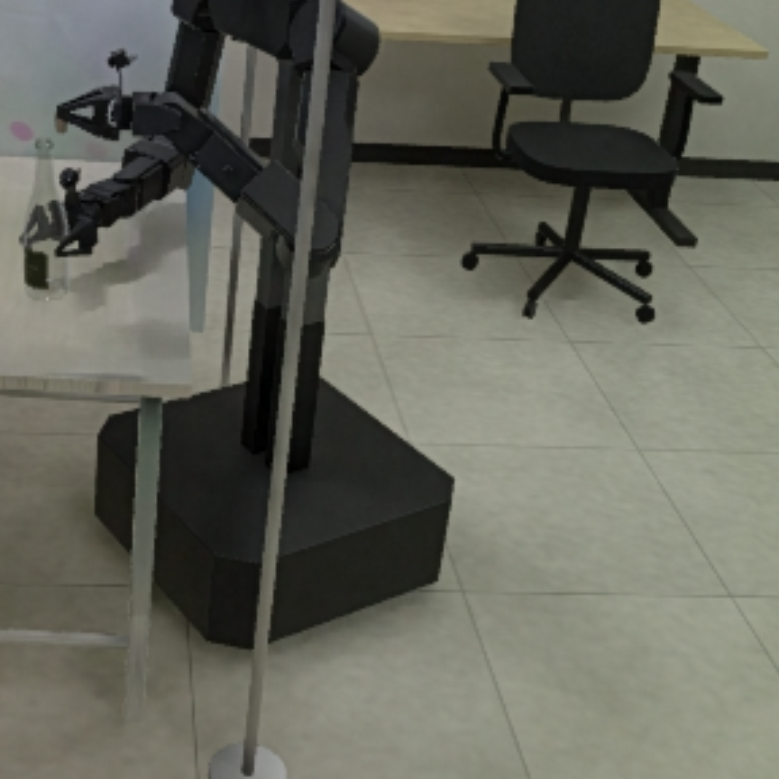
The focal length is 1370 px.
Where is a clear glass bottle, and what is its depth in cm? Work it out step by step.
Position in the image: (55, 285)
Edge pixels: (40, 138), (48, 299)
Apparent size = sqrt((48 - 40)^2 + (299 - 138)^2) = 161 px
Real size: about 28.9 cm
Depth = focal length * real size / apparent size = 1370 * 28.9 / 161 = 245.9 cm
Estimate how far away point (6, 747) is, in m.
2.45
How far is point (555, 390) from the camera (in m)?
3.80
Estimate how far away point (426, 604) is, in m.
2.90
